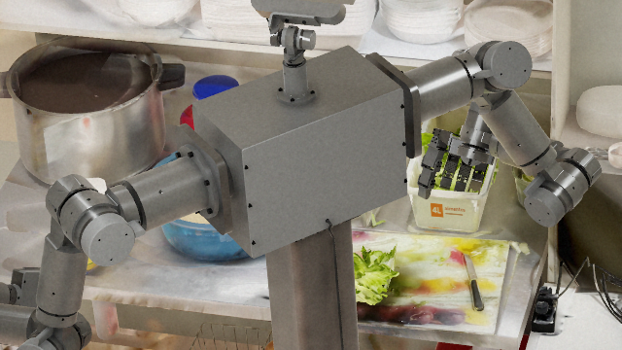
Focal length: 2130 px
Question: What distance is the black power plug at [543, 310] from the camera at?
A: 2.73 m B: 4.32 m C: 1.73 m
Answer: B: 4.32 m

Question: How far into the scene is the black handled knife at [468, 266], counting from the camera?
A: 9.24 m B: 40.71 m C: 4.40 m D: 19.40 m
Answer: C: 4.40 m

Question: Report the depth value at pixel [220, 218].
A: 5.13 m B: 3.55 m C: 7.40 m
Answer: B: 3.55 m

Question: How far is pixel [74, 203] from where the picture was taken?
A: 1.66 m B: 3.47 m
Answer: B: 3.47 m

Question: Of pixel [362, 242] and pixel [91, 232], which is a longer way from the camera?
A: pixel [91, 232] B: pixel [362, 242]
Answer: B: pixel [362, 242]

